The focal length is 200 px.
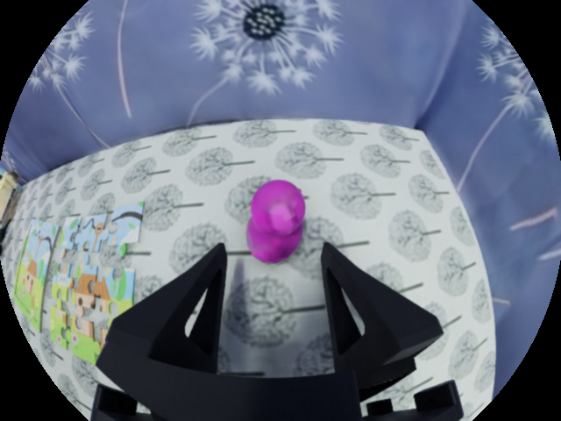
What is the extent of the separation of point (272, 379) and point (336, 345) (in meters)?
0.065

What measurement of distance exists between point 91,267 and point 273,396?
0.202 metres

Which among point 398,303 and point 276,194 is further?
point 276,194

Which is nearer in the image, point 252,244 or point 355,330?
point 355,330

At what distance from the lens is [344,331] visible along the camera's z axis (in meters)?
0.083

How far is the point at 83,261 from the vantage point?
0.121 m

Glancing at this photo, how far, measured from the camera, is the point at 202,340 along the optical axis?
0.256ft

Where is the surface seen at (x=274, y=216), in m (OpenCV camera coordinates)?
(-0.003, 0.003, 0.112)

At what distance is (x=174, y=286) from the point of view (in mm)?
61

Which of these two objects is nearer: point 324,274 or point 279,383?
point 279,383

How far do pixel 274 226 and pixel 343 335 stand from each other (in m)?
0.072

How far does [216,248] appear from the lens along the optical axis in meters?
0.098

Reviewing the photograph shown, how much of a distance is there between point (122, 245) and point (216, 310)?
12.0 cm

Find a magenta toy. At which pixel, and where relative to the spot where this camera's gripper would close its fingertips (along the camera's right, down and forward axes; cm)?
[283, 233], offset (0.6, -0.9, 0.8)

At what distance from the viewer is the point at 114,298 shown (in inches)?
4.34

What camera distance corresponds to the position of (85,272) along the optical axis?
11.7 cm

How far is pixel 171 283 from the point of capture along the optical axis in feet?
0.206

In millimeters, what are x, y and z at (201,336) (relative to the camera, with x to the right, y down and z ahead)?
(-40, 63, 79)
